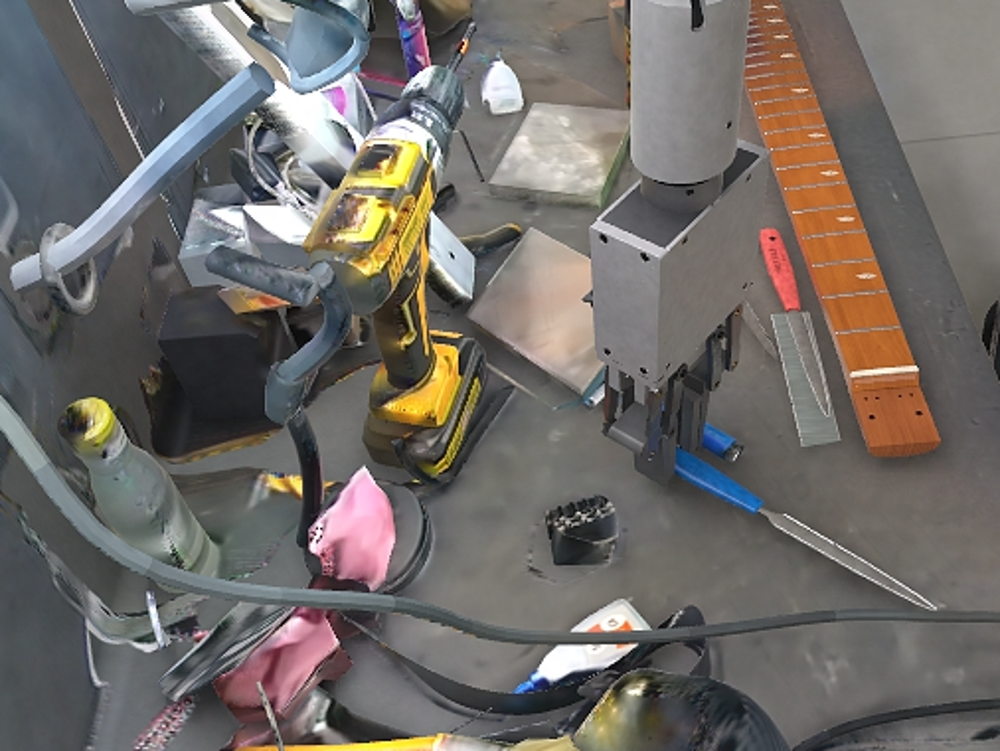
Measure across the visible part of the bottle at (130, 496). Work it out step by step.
Real size ≈ 4.3 cm
Edges: (104, 513), (167, 473)
Size in pixels = sqrt((167 - 104)^2 + (513 - 473)^2) = 75 px
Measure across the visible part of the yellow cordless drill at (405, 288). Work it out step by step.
Real size ≈ 24.0 cm
Edges: (386, 111), (427, 485)
Size in pixels = sqrt((427 - 386)^2 + (485 - 111)^2) = 376 px
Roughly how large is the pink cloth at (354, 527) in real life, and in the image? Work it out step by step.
Real size ≈ 5.1 cm
Edges: (326, 506), (391, 555)
Size in pixels = sqrt((391 - 326)^2 + (555 - 506)^2) = 81 px
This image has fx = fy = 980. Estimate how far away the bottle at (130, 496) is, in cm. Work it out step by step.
Distance from the camera = focal length * real size / size in pixels = 980 * 4.3 / 75 = 56.2 cm
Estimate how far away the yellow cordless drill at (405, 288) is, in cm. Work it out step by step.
Distance from the camera = focal length * real size / size in pixels = 980 * 24.0 / 376 = 62.6 cm
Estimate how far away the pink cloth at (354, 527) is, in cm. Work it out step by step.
Distance from the camera = focal length * real size / size in pixels = 980 * 5.1 / 81 = 61.7 cm
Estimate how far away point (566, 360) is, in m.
0.698
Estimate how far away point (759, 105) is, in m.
0.830
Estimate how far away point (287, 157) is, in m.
0.841
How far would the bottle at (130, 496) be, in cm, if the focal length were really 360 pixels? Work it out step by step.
Distance from the camera = focal length * real size / size in pixels = 360 * 4.3 / 75 = 20.6 cm
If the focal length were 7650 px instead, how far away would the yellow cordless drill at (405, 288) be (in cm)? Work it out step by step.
Distance from the camera = focal length * real size / size in pixels = 7650 * 24.0 / 376 = 488.3 cm
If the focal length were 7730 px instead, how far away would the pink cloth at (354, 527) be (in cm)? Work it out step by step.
Distance from the camera = focal length * real size / size in pixels = 7730 * 5.1 / 81 = 486.7 cm
